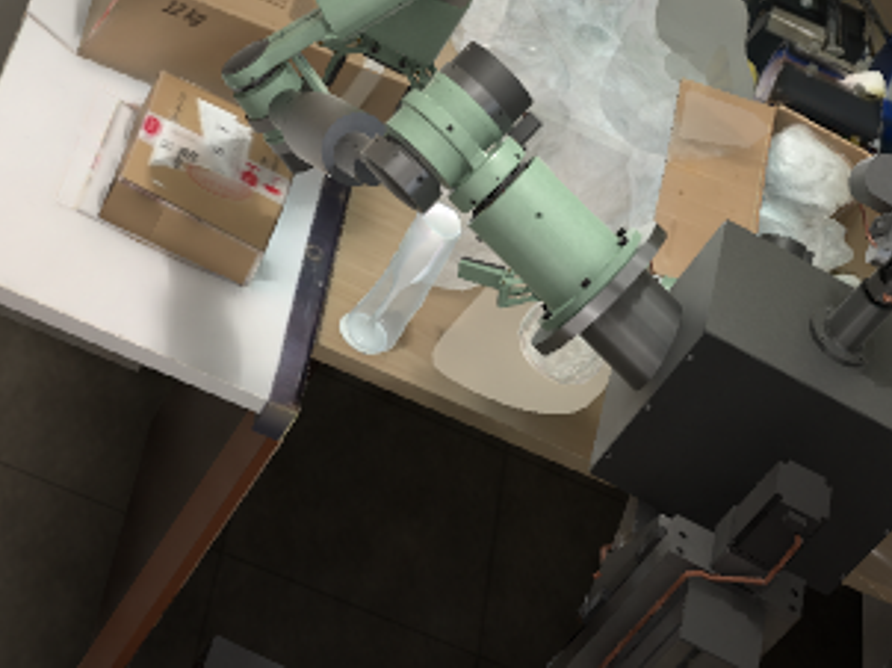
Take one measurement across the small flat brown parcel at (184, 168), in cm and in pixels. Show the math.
Real size ≈ 19.1 cm
Edge pixels: (127, 142), (279, 213)
Size in pixels = √((279 - 127)² + (213 - 142)²) = 168 px
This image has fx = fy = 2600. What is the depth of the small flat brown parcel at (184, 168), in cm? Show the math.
Distance from the camera = focal length · real size / size in pixels = 2600 · 19.1 / 168 = 295.6 cm
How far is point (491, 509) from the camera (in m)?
4.14
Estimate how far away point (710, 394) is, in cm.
240.1
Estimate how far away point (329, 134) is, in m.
2.55
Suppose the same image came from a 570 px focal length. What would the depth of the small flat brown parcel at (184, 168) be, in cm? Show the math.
Distance from the camera = focal length · real size / size in pixels = 570 · 19.1 / 168 = 64.8 cm
